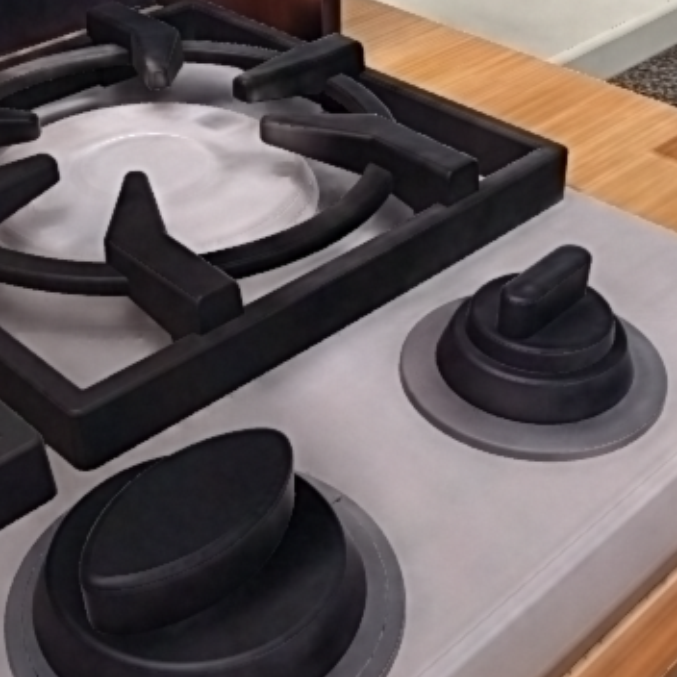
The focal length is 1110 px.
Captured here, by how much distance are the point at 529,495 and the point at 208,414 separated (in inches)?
2.30

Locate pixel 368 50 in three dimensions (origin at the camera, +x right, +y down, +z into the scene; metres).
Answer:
(0.009, -0.090, 0.360)

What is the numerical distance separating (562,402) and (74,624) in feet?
0.299

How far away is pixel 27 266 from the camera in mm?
212

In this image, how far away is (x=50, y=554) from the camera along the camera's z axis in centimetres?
15.7

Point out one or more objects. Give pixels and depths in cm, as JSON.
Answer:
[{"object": "stove knob", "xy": [154, 560], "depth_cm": 14.3}]

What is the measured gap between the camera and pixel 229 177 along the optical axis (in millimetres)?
255

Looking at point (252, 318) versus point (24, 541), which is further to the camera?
point (252, 318)

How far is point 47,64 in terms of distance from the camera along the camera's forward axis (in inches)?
11.26

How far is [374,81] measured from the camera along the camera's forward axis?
284 millimetres

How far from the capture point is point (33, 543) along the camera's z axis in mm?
174

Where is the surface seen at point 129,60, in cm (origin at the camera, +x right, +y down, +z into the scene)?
(-5.4, -7.1, 29.4)

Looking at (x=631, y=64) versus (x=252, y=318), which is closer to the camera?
(x=252, y=318)

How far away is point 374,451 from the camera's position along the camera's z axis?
0.192 metres

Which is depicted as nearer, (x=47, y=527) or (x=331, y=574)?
(x=331, y=574)

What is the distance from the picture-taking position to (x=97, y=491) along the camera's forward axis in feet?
0.549

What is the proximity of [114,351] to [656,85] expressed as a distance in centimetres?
152.4

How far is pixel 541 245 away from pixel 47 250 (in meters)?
0.105
